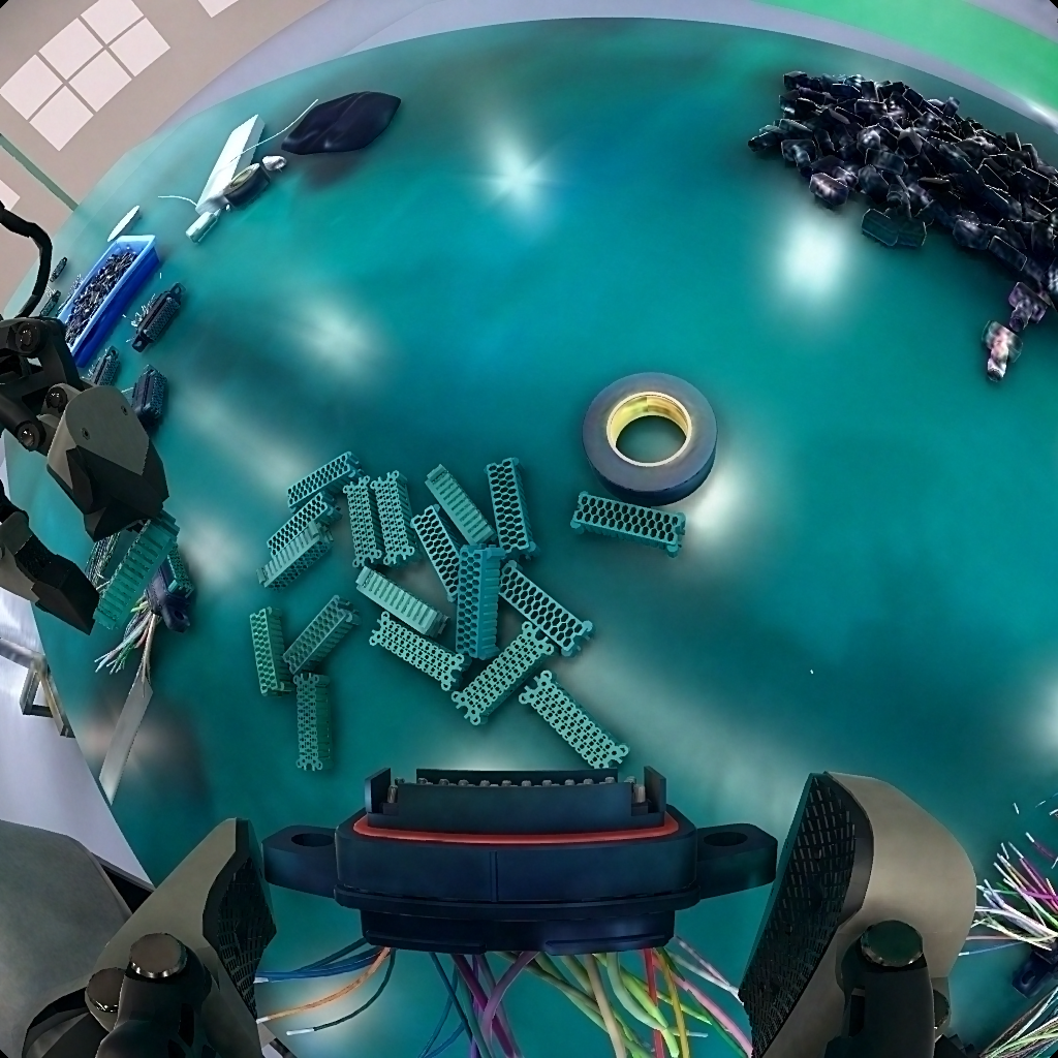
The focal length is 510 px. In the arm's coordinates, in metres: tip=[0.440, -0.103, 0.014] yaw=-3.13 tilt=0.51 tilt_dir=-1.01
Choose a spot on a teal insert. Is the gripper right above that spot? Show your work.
Teal insert: at (423, 652)
Where the gripper would land: (599, 768)
Offset right in the image ≈ -0.082 m
Offset up in the image ≈ 0.051 m
Image right, in the arm's axes = (cos(yaw), sin(yaw)) = (cos(-3.13), sin(-3.13)) = (-1.000, -0.012)
Image up, in the arm's axes = (-sin(yaw), cos(yaw)) = (0.012, -1.000)
Move = offset right · image right + offset up · image up = -0.082 · (-1.000, -0.012) + 0.051 · (0.012, -1.000) = (0.083, -0.050) m
Target = tip + move = (0.440, -0.103) + (0.083, -0.050) = (0.523, -0.153) m
Distance to move = √(0.083² + (-0.050)²) = 0.097 m
Lined up (within 0.02 m)? 0.097 ≥ 0.02, so no
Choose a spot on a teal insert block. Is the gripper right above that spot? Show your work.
Teal insert block: at (313, 685)
Where the gripper would land: (599, 768)
Offset right in the image ≈ -0.148 m
Offset up in the image ≈ 0.032 m
Image right, in the arm's axes = (cos(yaw), sin(yaw)) = (cos(-3.13), sin(-3.13)) = (-1.000, -0.012)
Image up, in the arm's axes = (-sin(yaw), cos(yaw)) = (0.012, -1.000)
Move = offset right · image right + offset up · image up = -0.148 · (-1.000, -0.012) + 0.032 · (0.012, -1.000) = (0.148, -0.030) m
Target = tip + move = (0.440, -0.103) + (0.148, -0.030) = (0.588, -0.133) m
Distance to move = √(0.148² + (-0.030)²) = 0.151 m
Lined up (within 0.02 m)? 0.151 ≥ 0.02, so no
